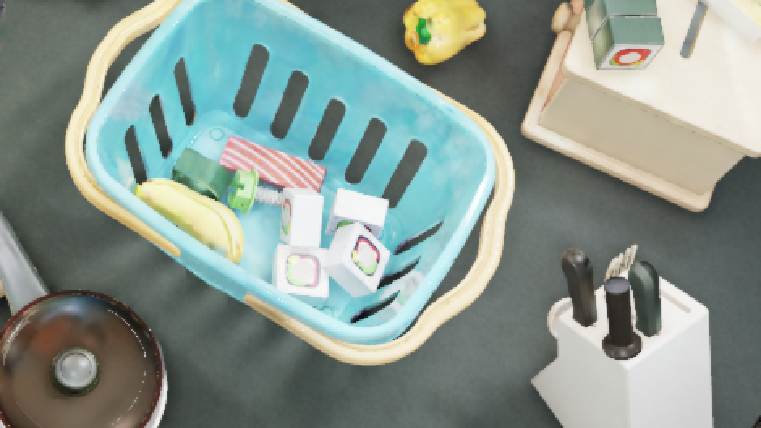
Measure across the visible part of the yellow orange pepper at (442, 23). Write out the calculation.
Actual span ≈ 6.2 cm
Edge pixels: (406, 45), (477, 3)
Span in pixels = √((477 - 406)² + (45 - 3)²) = 82 px
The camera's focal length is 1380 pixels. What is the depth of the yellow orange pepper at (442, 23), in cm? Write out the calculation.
Distance = focal length × actual span / span in pixels = 1380 × 6.2 / 82 = 104.3 cm
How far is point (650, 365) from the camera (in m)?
0.852
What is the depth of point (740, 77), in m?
0.950
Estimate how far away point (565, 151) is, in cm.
103.2
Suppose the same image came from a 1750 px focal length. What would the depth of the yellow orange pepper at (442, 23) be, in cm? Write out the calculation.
Distance = focal length × actual span / span in pixels = 1750 × 6.2 / 82 = 132.3 cm
